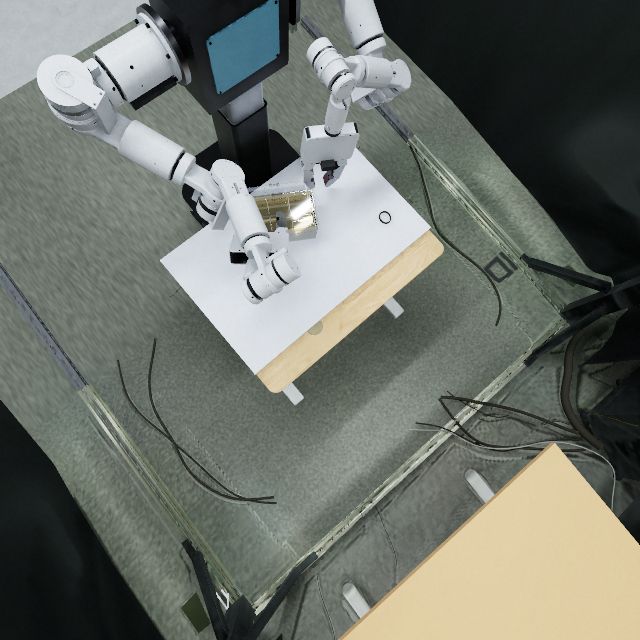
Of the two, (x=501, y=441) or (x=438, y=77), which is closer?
(x=501, y=441)

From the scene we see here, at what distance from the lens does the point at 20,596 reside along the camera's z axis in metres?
1.244

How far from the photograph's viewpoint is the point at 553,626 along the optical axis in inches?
43.47

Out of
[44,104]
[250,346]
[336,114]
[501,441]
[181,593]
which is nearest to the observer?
[336,114]

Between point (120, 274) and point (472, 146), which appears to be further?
point (472, 146)

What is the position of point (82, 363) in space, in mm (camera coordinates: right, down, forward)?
(-1049, 192, 1906)

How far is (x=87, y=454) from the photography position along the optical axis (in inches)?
72.01

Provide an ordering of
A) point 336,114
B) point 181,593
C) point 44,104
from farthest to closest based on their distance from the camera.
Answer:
point 44,104 → point 181,593 → point 336,114

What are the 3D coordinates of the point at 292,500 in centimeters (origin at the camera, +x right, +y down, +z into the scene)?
(-11.8, 77.3, 184.7)

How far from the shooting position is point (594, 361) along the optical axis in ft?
6.268

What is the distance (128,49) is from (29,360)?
58.60 inches

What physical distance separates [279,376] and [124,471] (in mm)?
934

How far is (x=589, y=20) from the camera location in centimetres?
152.7

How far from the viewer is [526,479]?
1.177 metres

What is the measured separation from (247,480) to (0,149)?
1.969 meters

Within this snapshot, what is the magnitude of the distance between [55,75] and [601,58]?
1.784 meters

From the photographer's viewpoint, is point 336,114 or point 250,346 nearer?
point 336,114

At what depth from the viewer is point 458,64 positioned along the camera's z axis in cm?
213.6

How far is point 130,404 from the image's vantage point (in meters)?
1.883

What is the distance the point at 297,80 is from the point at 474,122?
3.154 feet

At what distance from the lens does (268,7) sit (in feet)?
3.364

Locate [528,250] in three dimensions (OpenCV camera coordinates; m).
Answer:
(1.049, -0.350, 2.172)

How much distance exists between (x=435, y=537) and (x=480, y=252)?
1341 mm
